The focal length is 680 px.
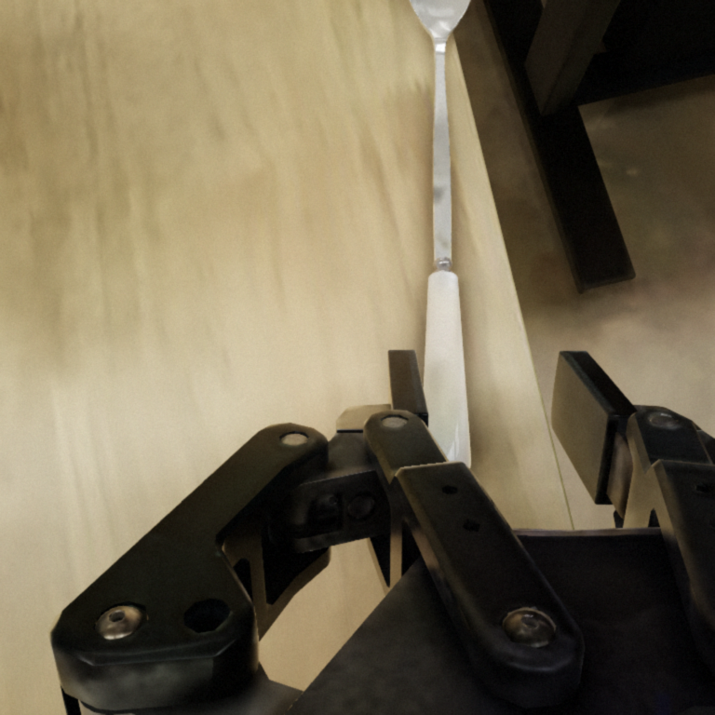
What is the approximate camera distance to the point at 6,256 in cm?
20.3

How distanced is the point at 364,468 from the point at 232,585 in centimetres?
4.1

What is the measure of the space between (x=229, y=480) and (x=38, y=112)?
162mm

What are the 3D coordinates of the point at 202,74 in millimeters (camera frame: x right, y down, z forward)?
(-49, -89, 214)

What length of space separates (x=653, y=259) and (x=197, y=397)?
2.802ft

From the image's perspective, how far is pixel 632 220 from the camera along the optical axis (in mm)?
921

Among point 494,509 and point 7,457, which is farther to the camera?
point 7,457

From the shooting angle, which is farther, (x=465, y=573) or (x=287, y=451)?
(x=287, y=451)

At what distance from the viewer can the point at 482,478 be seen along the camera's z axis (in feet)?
0.622

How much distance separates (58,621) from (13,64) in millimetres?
197

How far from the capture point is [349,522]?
125 mm

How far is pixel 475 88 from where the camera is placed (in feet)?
3.150

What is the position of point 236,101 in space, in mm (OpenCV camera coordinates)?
(-38, -80, 212)

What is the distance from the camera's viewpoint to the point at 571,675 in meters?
0.070

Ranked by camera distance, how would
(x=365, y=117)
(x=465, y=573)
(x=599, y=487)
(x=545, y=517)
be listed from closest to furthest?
(x=465, y=573) → (x=599, y=487) → (x=545, y=517) → (x=365, y=117)

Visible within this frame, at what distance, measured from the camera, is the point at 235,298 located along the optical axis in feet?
0.656

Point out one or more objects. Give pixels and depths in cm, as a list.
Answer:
- spoon (440, 314): 18.9 cm

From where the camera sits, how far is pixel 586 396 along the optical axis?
14.8cm
